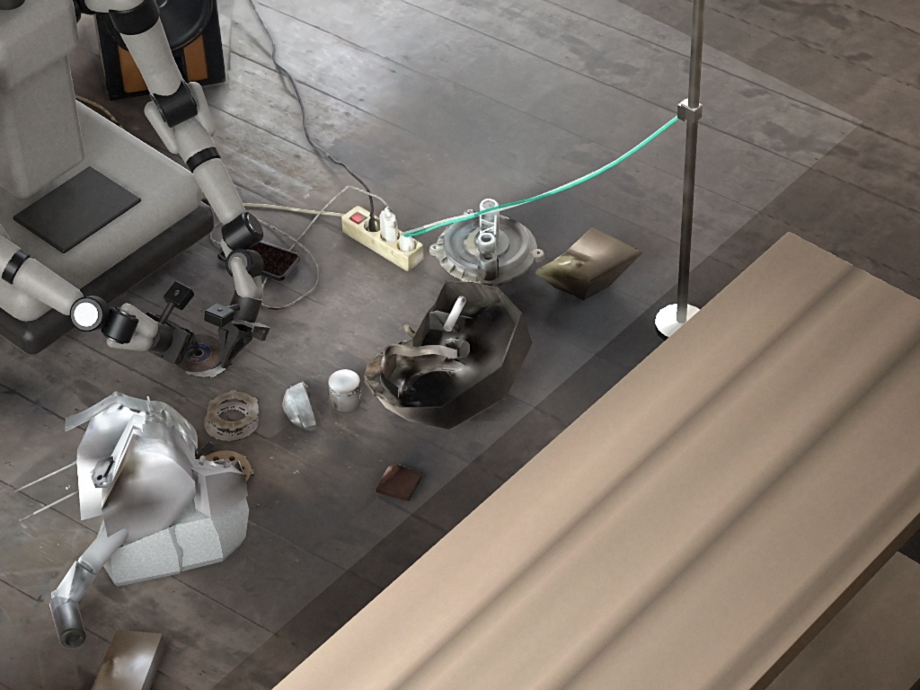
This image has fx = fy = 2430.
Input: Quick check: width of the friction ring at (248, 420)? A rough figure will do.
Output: around 0.1 metres
